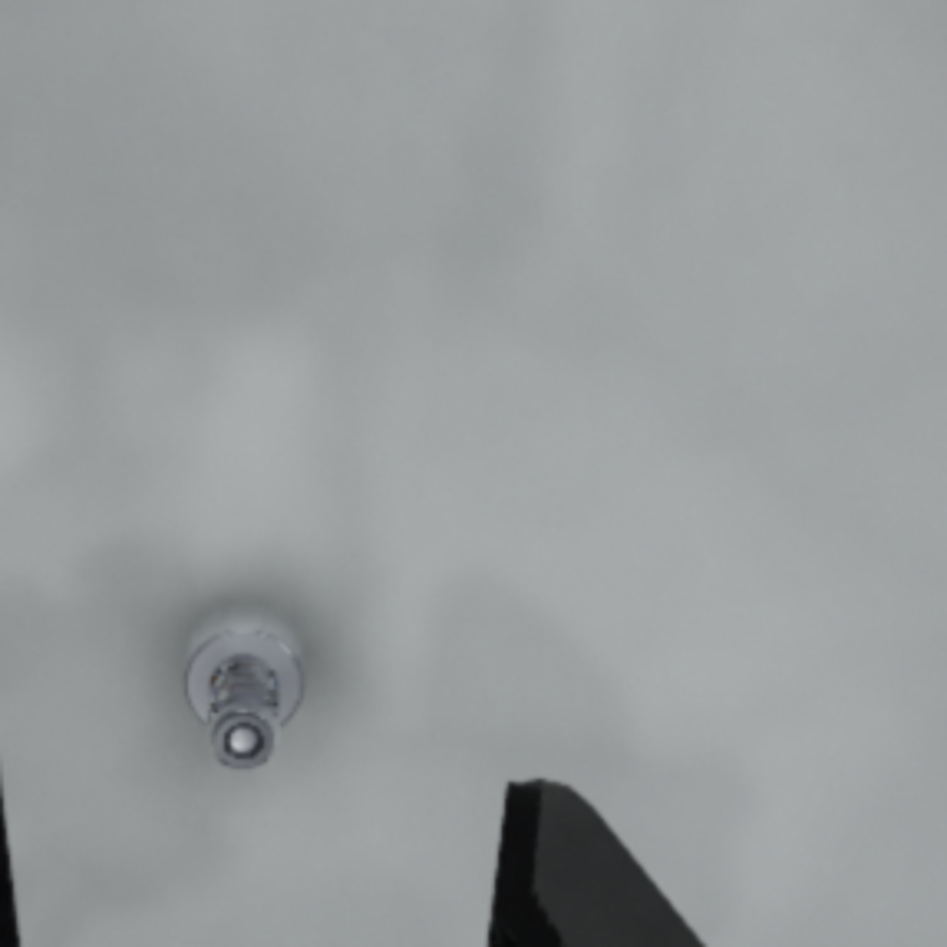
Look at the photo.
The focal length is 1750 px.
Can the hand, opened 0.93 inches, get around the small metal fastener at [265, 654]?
yes
